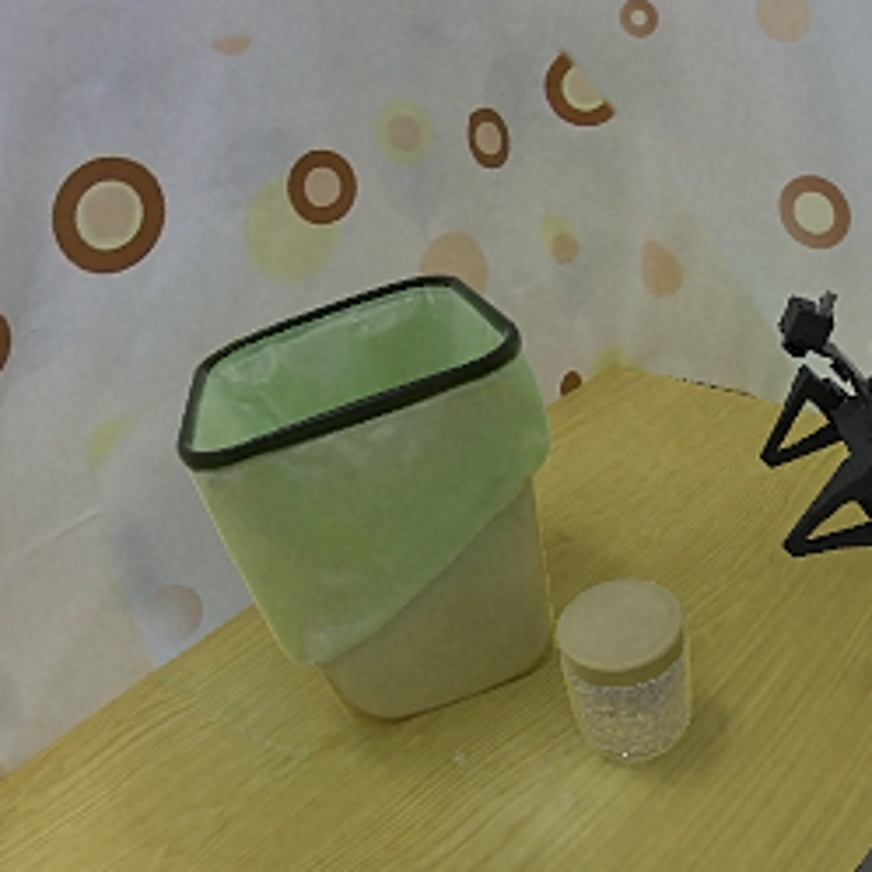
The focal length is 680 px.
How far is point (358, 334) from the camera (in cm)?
53.1
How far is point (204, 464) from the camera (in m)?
0.368
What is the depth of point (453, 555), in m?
0.441
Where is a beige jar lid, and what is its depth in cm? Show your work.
Location: (621, 635)
Edges: (561, 645), (686, 620)
Span in pixels = sqrt((686 - 561)^2 + (645 - 620)^2) = 127 px
Real span: about 8.0 cm
Distance = focal length * real span / span in pixels = 680 * 8.0 / 127 = 42.8 cm
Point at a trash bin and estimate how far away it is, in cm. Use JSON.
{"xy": [379, 516], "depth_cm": 40.9}
